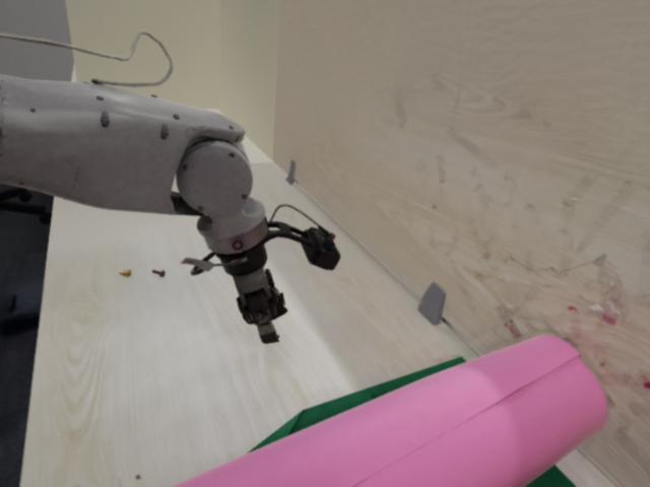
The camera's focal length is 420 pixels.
farther from lens, the spot at pixel (x=176, y=199) or the spot at pixel (x=403, y=443):
the spot at pixel (x=176, y=199)
farther from lens, the spot at pixel (x=304, y=413) or the spot at pixel (x=74, y=153):
the spot at pixel (x=304, y=413)
camera-to-spot at pixel (x=375, y=440) distance:
341 mm
lens-to-spot at pixel (x=445, y=433) distance:
360 mm
the spot at pixel (x=24, y=182) depth from viewpoint:
329 mm
